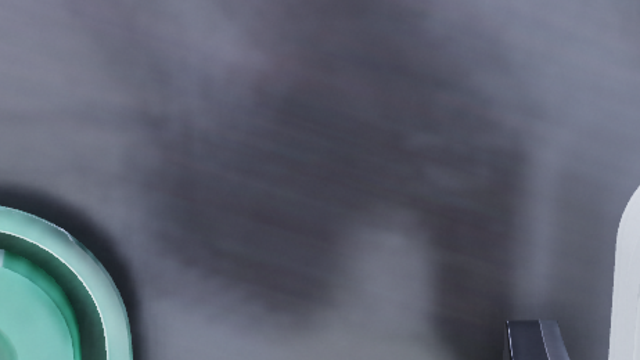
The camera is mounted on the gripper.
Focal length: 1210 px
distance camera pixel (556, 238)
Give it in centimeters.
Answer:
Approx. 17.6 cm.
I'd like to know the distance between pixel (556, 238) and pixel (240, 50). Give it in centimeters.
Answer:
Approx. 5.3 cm.
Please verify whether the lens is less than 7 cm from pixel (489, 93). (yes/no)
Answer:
No.
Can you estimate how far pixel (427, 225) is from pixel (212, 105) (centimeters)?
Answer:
Approx. 3.5 cm.
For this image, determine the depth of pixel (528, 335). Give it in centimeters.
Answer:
Approx. 15.8 cm.
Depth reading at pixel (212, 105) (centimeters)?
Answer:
Approx. 16.8 cm.
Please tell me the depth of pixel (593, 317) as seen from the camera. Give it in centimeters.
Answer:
Approx. 17.9 cm.
